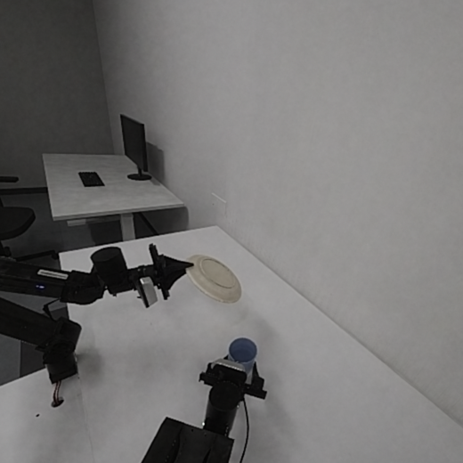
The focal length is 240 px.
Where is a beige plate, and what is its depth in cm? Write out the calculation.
Pixel: (213, 274)
Edge pixels: (190, 255), (236, 301)
Size in the image = √((236 − 190)² + (301 − 255)²) = 65 px
Actual size ≈ 19.0 cm
Depth = focal length × actual size / size in the image = 240 × 19.0 / 65 = 70.2 cm
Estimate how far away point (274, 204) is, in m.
1.08
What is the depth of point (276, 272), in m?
1.18
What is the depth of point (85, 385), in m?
0.61
